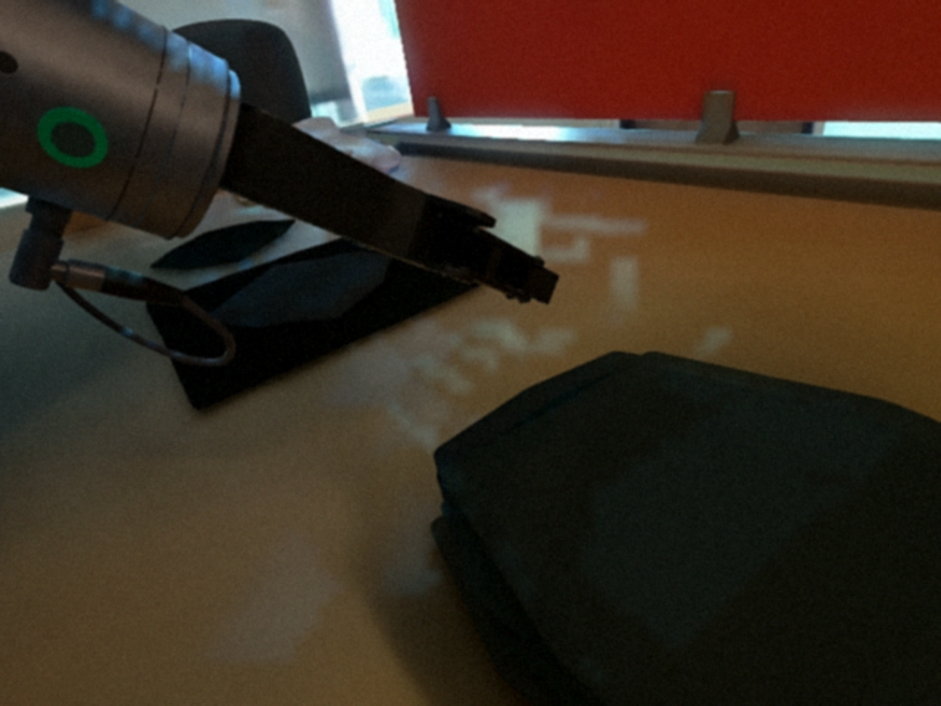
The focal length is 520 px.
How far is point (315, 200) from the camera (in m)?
0.17
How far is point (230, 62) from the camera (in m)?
1.62
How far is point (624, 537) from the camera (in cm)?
18.0
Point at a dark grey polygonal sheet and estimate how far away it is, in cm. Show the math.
Position in the image: (263, 305)
Endpoints: (216, 307), (385, 278)
Size in pixels = sqrt((385 - 216)^2 + (307 - 278)^2) = 171 px
Actual size: about 18.5 cm
Depth = focal length * actual size / size in pixels = 520 * 18.5 / 171 = 56.3 cm
